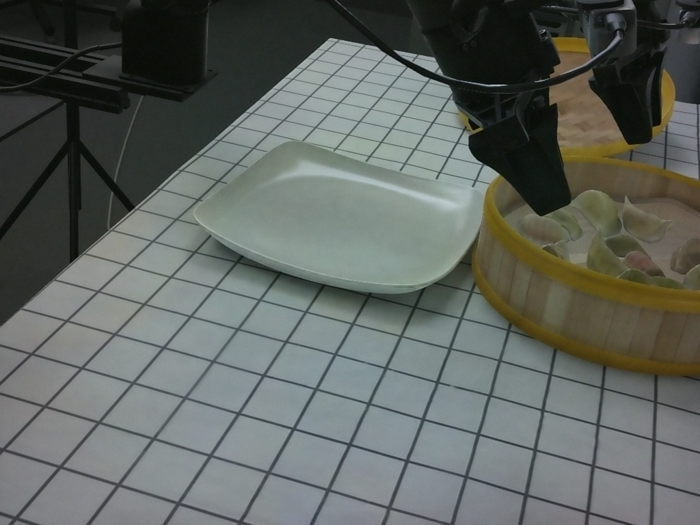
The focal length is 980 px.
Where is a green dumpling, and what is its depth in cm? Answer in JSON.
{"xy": [592, 208], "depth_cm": 91.4}
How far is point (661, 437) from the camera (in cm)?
69.5
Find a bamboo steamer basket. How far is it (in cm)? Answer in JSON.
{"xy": [627, 325], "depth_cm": 74.8}
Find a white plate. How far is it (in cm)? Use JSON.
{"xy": [286, 217], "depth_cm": 91.0}
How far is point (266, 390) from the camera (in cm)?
69.0
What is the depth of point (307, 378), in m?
0.707
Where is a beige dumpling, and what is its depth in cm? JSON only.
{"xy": [653, 230], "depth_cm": 88.9}
